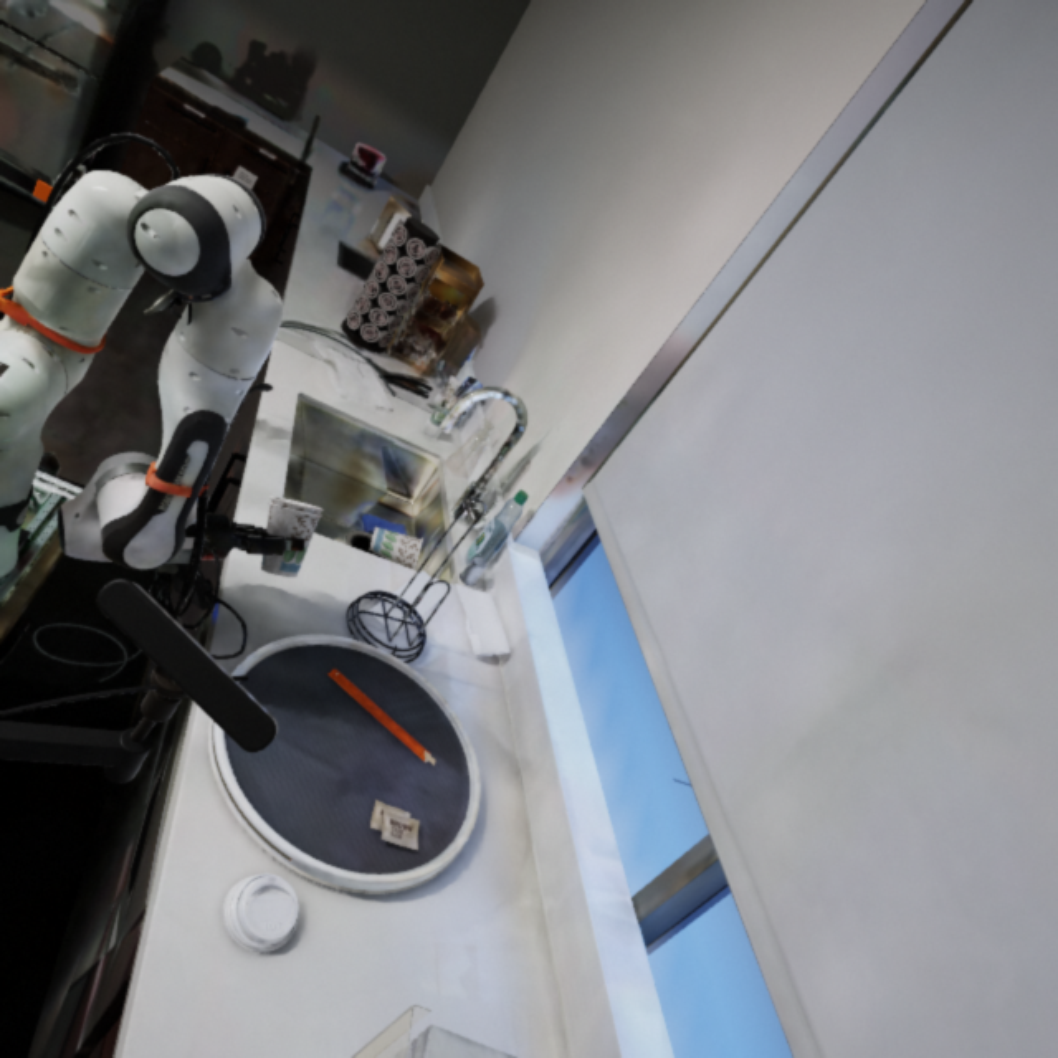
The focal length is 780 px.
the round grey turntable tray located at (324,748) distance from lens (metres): 1.21
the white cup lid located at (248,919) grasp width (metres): 0.09
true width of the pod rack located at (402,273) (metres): 0.15
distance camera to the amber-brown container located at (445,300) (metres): 2.59
